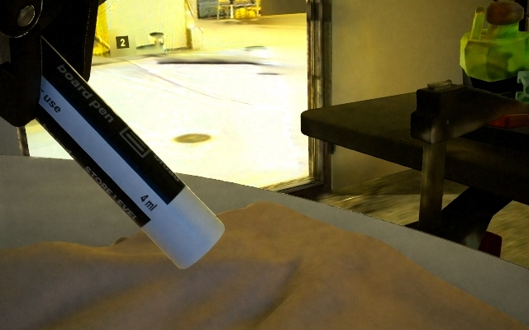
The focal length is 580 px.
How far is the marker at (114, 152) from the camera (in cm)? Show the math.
Real size ≈ 1.8 cm
Edges: (90, 176), (136, 132)
Size in pixels = √((136 − 90)² + (176 − 132)²) = 64 px
Distance from the camera = focal length × real size / size in pixels = 580 × 1.8 / 64 = 16.3 cm
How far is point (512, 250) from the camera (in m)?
1.900
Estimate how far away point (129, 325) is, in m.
0.219
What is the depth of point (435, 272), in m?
0.275
